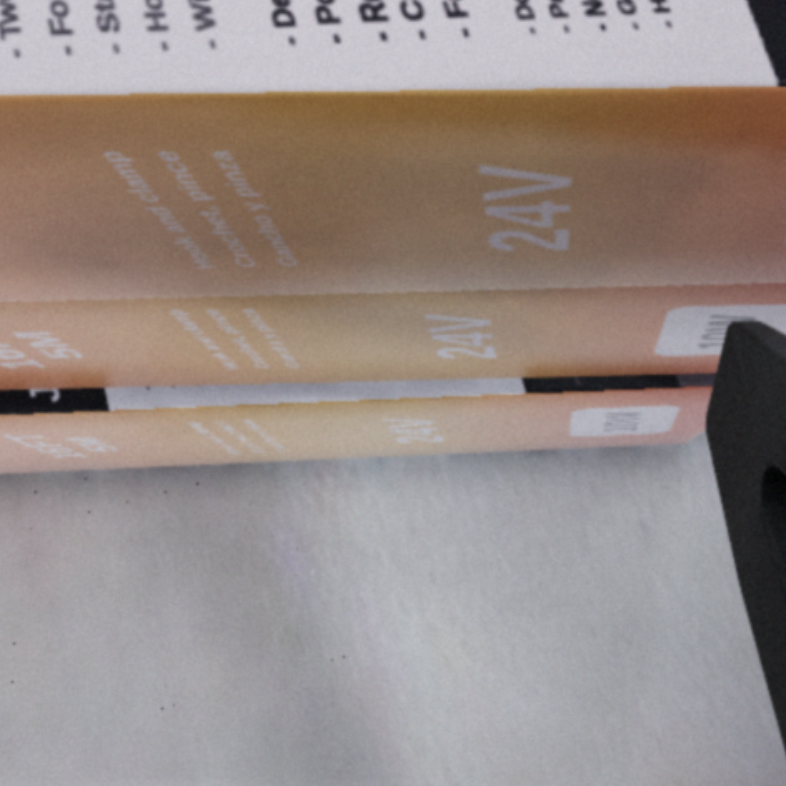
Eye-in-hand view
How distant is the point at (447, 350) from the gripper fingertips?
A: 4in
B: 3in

B: 3in

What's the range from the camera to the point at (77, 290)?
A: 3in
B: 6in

B: 6in

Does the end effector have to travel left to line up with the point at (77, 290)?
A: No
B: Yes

B: Yes

